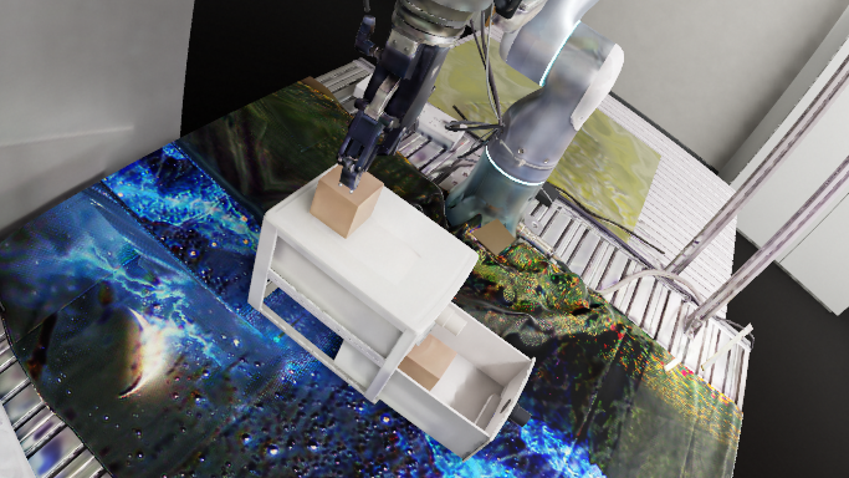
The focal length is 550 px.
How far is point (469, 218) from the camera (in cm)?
99.9
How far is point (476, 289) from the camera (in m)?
0.970
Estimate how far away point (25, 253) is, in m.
0.682
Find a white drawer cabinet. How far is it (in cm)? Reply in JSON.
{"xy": [385, 289], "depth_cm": 64.4}
